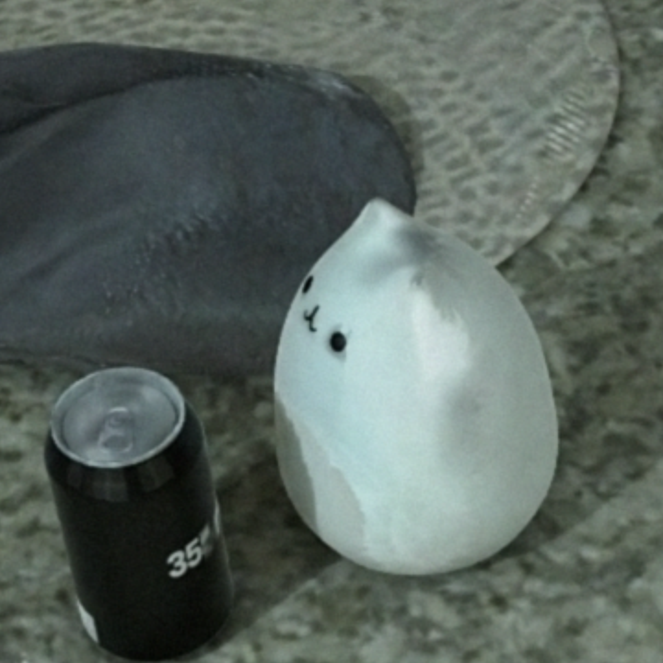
Camera distance of the spot at (x=634, y=266), in centimetres? No need to be exact.
Answer:
139 cm.
Tell me how far into the scene the drink can at pixel (x=164, y=525) sits, measured from the camera. Report lengths in centimetres. No need to be exact.
Answer:
118 cm.
What's the distance to the gray cloth at pixel (x=124, y=214) from the camera position, in centimetres? No need to be exact.
Answer:
135 cm.
What distance is there between the gray cloth at pixel (x=124, y=214) and the drink can at pixel (x=164, y=525), in centimetres? No need to be exact.
Answer:
22 cm.
I need to know which is nearer the camera, the spot at (x=37, y=363) or the night light at pixel (x=378, y=348).
Answer:
The night light at pixel (x=378, y=348).
